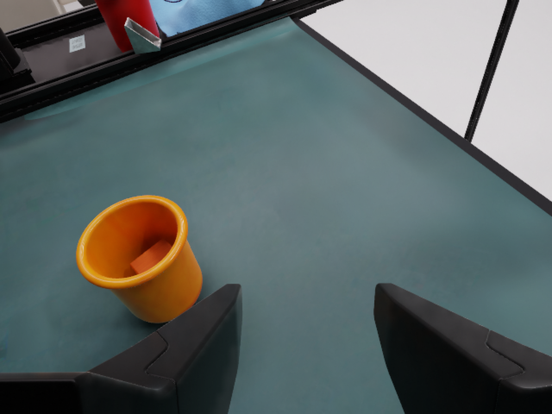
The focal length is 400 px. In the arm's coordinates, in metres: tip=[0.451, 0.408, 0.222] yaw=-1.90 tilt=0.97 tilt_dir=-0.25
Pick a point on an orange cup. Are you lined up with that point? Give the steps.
Orange cup: pixel (146, 291)
Spot straight below the gripper: below the image
Error right in the image: about -0.086 m
Error up in the image: about 0.051 m
Image right, in the arm's axes = (cos(yaw), sin(yaw)) = (cos(-1.90), sin(-1.90)) = (-0.323, -0.946)
Image up, in the arm's axes = (-sin(yaw), cos(yaw)) = (0.946, -0.323)
Move = error right * image right + error up * image up = -0.086 * (-0.323, -0.946) + 0.051 * (0.946, -0.323) = (0.076, 0.065) m
Target = tip + move = (0.451, 0.408) + (0.076, 0.065) = (0.527, 0.473) m
Length of the move = sqrt(0.076^2 + 0.065^2) = 0.100 m
Lined up (within 0.02 m)? 0.100 >= 0.02, so no
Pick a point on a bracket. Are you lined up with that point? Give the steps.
Bracket: pixel (145, 44)
Spot straight below the gripper: below the image
Error right in the image: about -0.158 m
Error up in the image: about 0.356 m
Image right, in the arm's axes = (cos(yaw), sin(yaw)) = (cos(-1.90), sin(-1.90)) = (-0.323, -0.946)
Image up, in the arm's axes = (-sin(yaw), cos(yaw)) = (0.946, -0.323)
Move = error right * image right + error up * image up = -0.158 * (-0.323, -0.946) + 0.356 * (0.946, -0.323) = (0.388, 0.034) m
Target = tip + move = (0.451, 0.408) + (0.388, 0.034) = (0.839, 0.442) m
Length of the move = sqrt(0.388^2 + 0.034^2) = 0.389 m
Lined up (within 0.02 m)? 0.389 >= 0.02, so no
